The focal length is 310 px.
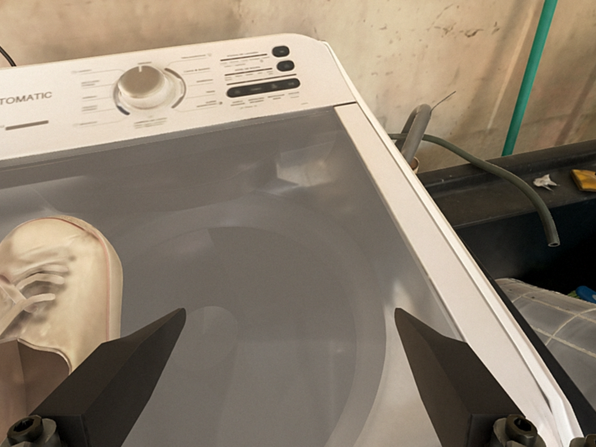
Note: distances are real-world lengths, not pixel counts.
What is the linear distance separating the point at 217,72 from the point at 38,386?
399mm

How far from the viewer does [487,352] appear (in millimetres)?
217

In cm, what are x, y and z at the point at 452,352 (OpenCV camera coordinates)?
(4.5, 3.7, 8.8)

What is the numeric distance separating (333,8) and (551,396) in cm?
67.5

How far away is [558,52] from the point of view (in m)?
0.767

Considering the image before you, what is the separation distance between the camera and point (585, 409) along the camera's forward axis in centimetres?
28.9

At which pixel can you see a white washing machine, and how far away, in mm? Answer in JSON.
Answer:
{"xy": [227, 82], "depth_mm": 434}

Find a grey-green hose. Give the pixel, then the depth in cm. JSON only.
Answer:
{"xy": [548, 220], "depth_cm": 42.6}

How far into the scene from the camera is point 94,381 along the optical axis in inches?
3.16

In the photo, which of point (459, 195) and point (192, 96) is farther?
point (459, 195)

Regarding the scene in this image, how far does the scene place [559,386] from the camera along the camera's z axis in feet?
0.999

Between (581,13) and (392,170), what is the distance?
2.642ft

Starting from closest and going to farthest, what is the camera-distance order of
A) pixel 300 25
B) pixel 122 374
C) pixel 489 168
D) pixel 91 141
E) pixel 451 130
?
pixel 122 374
pixel 91 141
pixel 489 168
pixel 300 25
pixel 451 130

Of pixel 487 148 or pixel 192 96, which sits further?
pixel 487 148

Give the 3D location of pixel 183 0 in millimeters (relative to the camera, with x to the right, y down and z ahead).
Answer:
(-199, -390, 546)

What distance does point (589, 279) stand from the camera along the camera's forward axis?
70.0 centimetres

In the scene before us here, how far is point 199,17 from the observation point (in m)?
0.568

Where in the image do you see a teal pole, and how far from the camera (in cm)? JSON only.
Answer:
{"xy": [524, 96], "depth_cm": 70.7}

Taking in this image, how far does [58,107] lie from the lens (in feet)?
1.348

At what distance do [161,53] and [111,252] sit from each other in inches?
12.97
